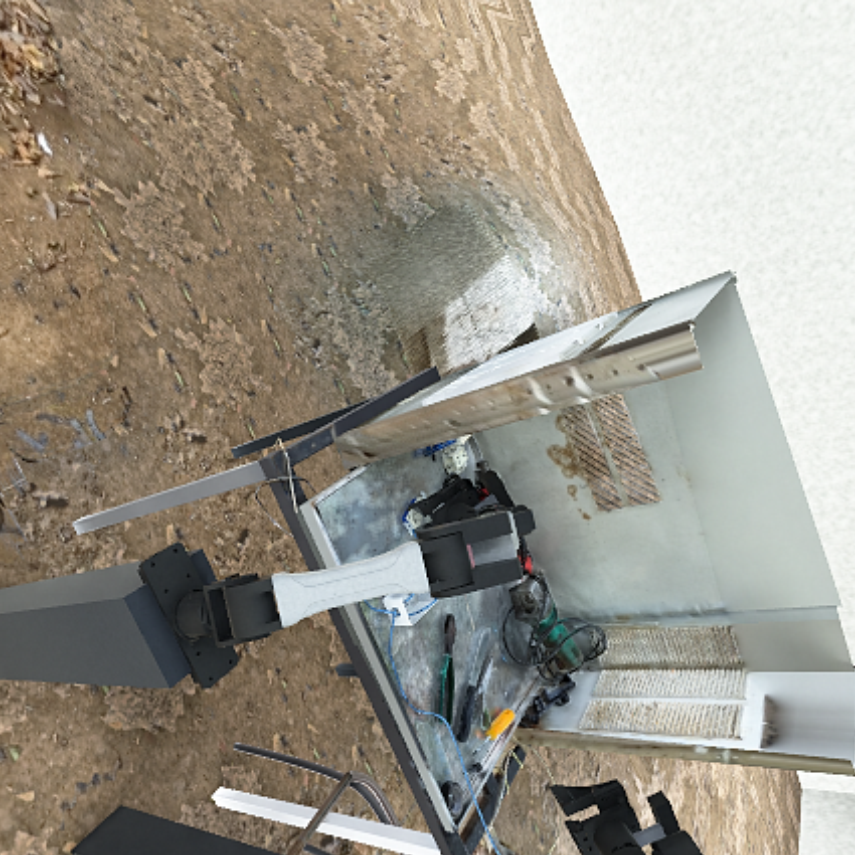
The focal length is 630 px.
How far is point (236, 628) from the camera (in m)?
0.796
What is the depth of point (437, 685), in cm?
126.0
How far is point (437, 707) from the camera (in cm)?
124.2
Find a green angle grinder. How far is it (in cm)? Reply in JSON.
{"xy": [550, 634], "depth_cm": 151.1}
